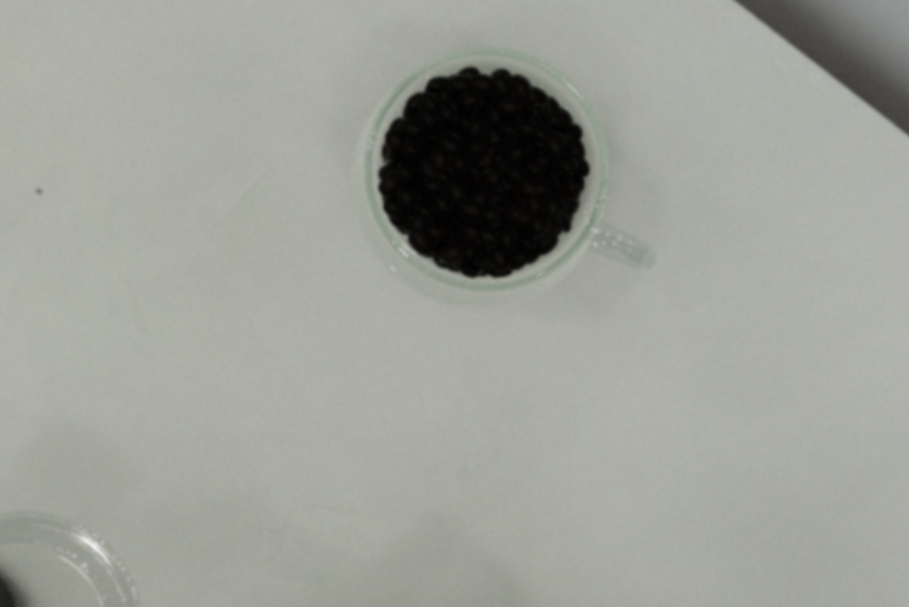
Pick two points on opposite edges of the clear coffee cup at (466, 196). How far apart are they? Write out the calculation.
Real span ≈ 10.0 cm
Opposite edges: (366, 241), (604, 137)
Span in pixels = √((604 - 366)² + (241 - 137)²) = 260 px
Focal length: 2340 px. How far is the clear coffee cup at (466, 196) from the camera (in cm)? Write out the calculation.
Depth = focal length · real span / span in pixels = 2340 · 10.0 / 260 = 90.0 cm
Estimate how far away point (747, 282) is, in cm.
93.1
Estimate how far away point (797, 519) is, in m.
0.92
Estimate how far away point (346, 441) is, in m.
0.92
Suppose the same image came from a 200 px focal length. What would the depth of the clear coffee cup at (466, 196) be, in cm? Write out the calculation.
Depth = focal length · real span / span in pixels = 200 · 10.0 / 260 = 7.7 cm
